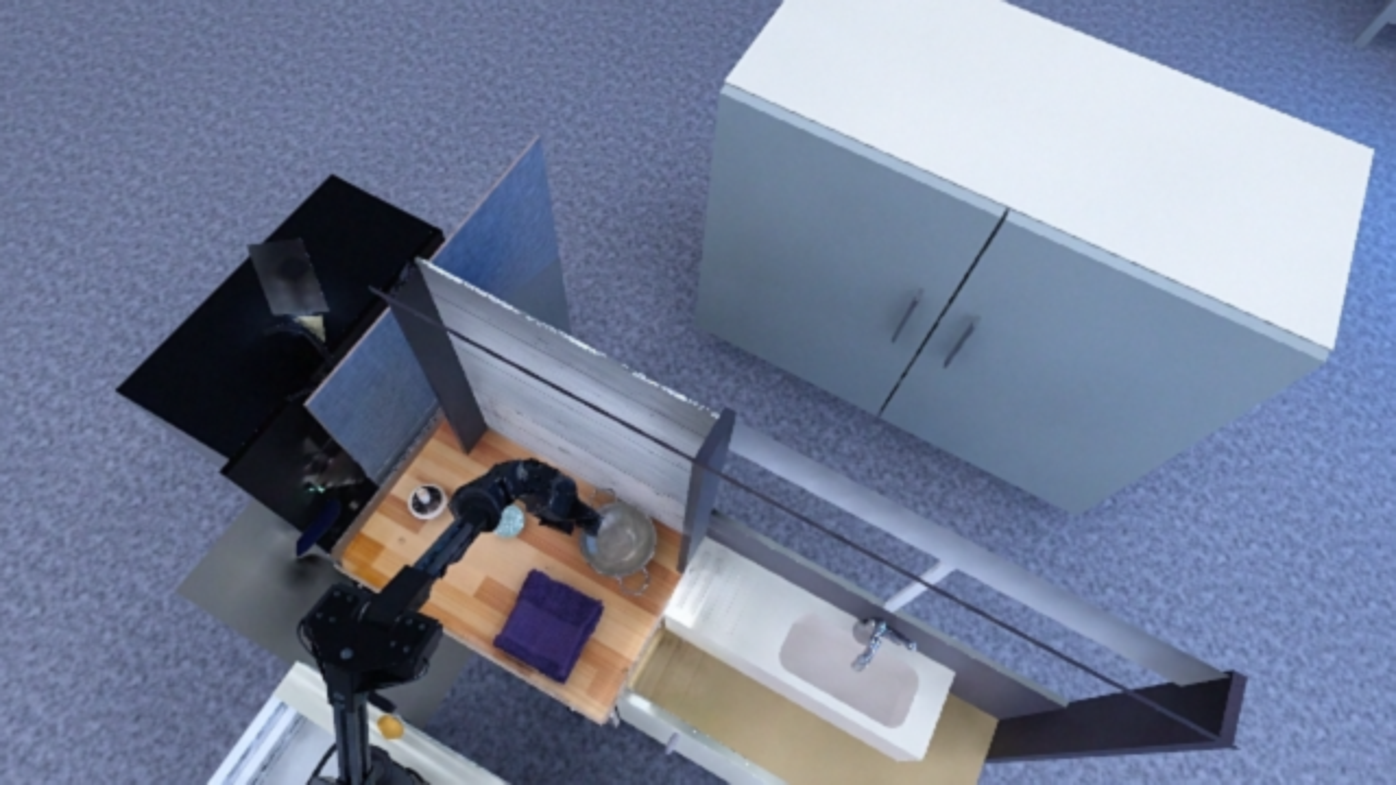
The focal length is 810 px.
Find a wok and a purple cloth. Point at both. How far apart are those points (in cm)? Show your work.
Wok: at (635, 544), depth ≈ 107.5 cm
Purple cloth: at (548, 622), depth ≈ 101.9 cm
Difference in the image plane ≈ 13.8 cm
Depth difference = 107.5 - 101.9 = 5.6 cm
Straight-line distance = √(difference in the image plane² + depth difference²) = √(13.8² + 5.6²) = 14.9 cm
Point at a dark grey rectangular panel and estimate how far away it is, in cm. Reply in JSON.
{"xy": [284, 278], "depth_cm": 119.8}
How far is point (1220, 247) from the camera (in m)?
1.117
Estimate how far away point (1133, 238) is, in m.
1.115
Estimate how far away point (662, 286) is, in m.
1.888
